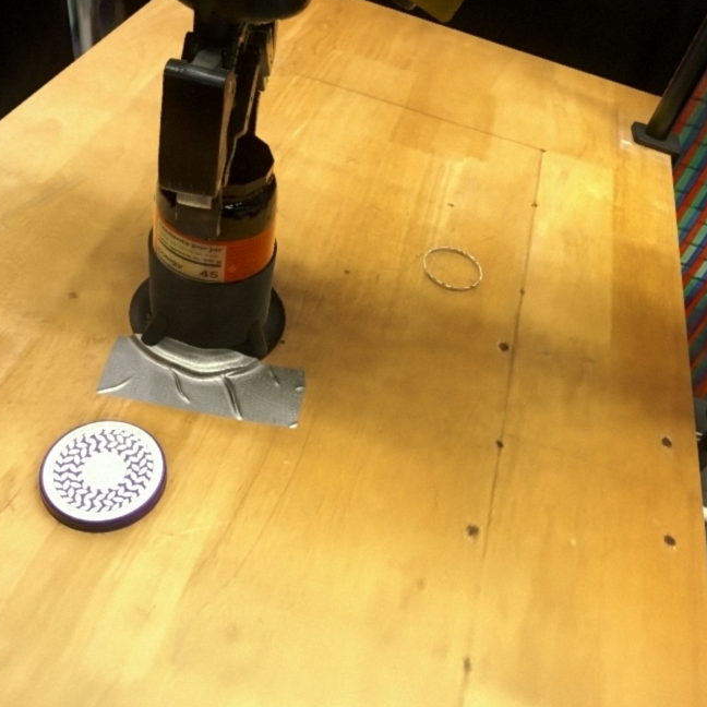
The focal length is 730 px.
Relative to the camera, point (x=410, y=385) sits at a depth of 501mm.
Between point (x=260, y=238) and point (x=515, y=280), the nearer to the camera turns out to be point (x=260, y=238).
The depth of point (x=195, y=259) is 421mm.
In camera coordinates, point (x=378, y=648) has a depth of 380mm.
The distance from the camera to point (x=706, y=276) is 1344mm.
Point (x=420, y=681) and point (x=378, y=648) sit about 26mm from each other.
